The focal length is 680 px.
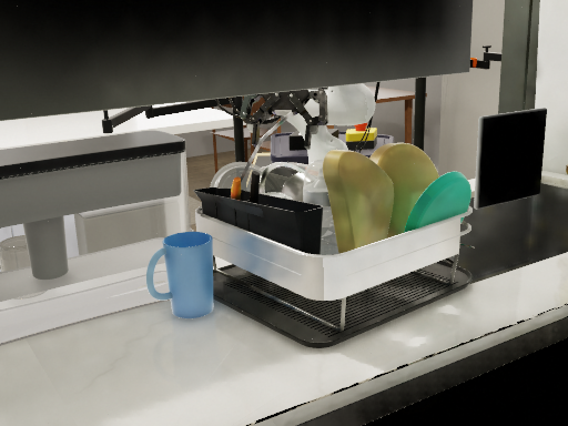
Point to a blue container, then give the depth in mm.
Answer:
[193, 286], 1017 mm

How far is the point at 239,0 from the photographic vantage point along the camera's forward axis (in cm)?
64.2

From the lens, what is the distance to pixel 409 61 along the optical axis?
0.77m

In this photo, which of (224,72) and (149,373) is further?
(149,373)

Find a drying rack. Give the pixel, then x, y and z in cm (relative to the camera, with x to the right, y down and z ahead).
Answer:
(368,292), at (13.6, 12.7, 109.1)

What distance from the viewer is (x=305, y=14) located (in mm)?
684

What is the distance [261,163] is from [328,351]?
1910 millimetres

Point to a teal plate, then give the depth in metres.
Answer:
(445, 199), 1.021 metres

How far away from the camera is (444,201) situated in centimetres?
102.2

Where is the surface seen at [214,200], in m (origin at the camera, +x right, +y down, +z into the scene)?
(-0.110, -0.020, 1.079)

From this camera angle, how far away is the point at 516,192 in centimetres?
91.0

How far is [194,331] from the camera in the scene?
99.5 centimetres

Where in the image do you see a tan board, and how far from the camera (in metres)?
(354, 173), 0.995 metres

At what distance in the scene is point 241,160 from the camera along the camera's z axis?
222.4cm

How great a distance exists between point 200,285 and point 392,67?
450mm

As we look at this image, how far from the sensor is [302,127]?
71.89 inches

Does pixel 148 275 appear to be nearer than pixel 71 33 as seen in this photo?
No

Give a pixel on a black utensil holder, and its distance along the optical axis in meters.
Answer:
(273, 216), 0.964 meters

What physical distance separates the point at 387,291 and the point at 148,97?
0.60 meters

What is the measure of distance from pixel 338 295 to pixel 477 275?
949mm

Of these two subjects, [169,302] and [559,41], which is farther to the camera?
[559,41]

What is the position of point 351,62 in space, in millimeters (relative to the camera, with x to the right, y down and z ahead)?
(72, -160, 728)
